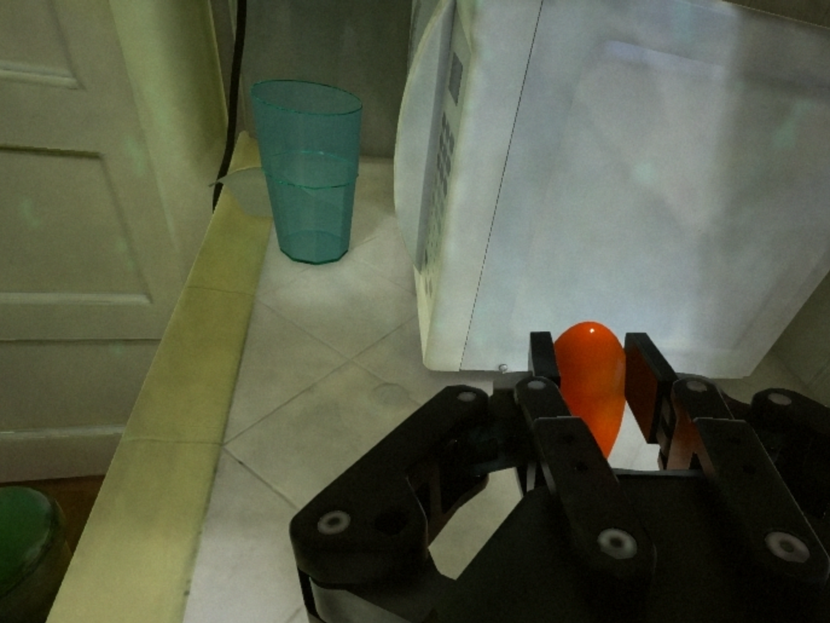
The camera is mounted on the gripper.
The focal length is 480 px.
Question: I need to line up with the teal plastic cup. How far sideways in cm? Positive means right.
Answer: -18.3

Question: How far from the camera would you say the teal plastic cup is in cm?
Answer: 38.6

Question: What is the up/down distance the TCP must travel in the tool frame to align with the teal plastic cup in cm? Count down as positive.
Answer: -4.8

